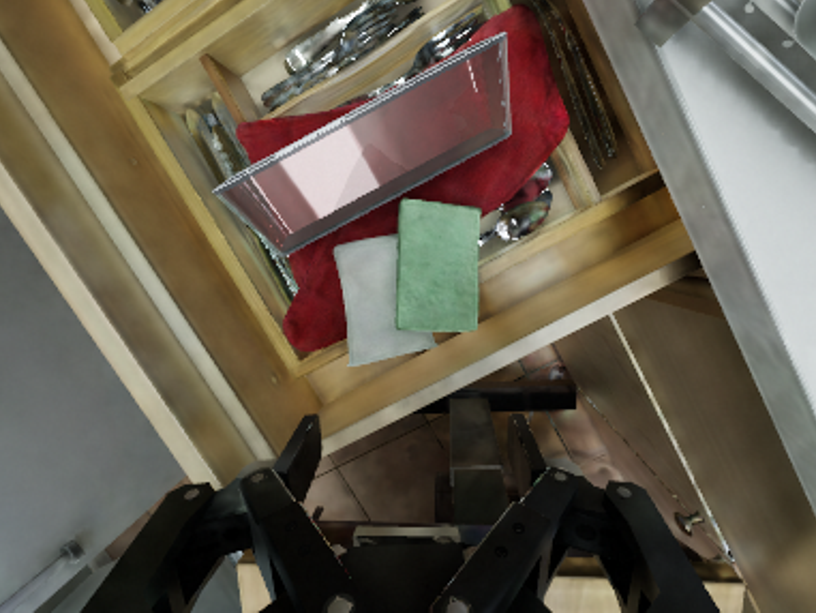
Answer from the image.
Operator question: is the silver dish rack at column 667, row 24 on the right of the gripper? Reply YES or NO.
YES
what sideways move puts the gripper in line with the clear plastic container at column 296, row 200?
To be in line with the clear plastic container, the fingertips should slide 8.7 centimetres to the left.
The green sponge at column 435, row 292, left or right of the fingertips, and how much?
The left/right displacement of the green sponge relative to the tool tip is 1.3 centimetres to the right.
Sideways adjustment for the whitish rectangular block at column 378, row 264?
Taken left-right from the claw, the whitish rectangular block is located 3.5 centimetres to the left.
To aim the TCP right at the whitish rectangular block, is that up or down in the image?
To aim directly at the whitish rectangular block, the end effector must shift, in its own camera frame, up.
